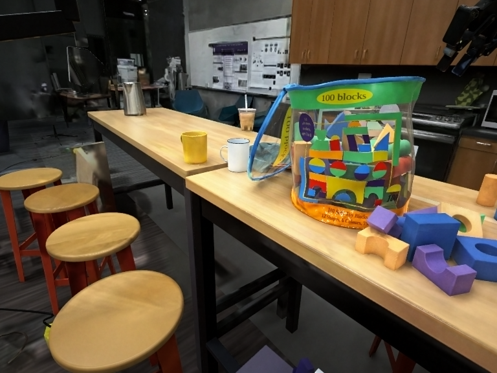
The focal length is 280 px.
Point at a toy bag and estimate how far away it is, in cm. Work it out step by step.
Pixel: (363, 173)
Edges: (256, 137), (415, 156)
Span in the image = sqrt((415 - 256)^2 + (156 - 137)^2) = 160 px
Physical span: about 33.0 cm
Depth = focal length * physical span / span in the image = 280 * 33.0 / 160 = 57.8 cm
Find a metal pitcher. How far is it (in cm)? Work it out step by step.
Pixel: (134, 96)
Edges: (133, 82), (135, 115)
Span in the image = sqrt((135 - 133)^2 + (115 - 82)^2) = 33 px
Physical span: about 22.1 cm
Depth = focal length * physical span / span in the image = 280 * 22.1 / 33 = 187.5 cm
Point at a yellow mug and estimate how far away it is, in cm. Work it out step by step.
Pixel: (196, 142)
Edges: (183, 147), (206, 147)
Span in the image = 206 - 183 = 23 px
Physical span: about 8.1 cm
Depth = focal length * physical span / span in the image = 280 * 8.1 / 23 = 98.6 cm
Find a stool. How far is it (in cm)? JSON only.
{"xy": [88, 232], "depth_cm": 114.0}
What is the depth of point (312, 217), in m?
0.632
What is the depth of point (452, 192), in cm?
79.2
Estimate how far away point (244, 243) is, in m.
0.728
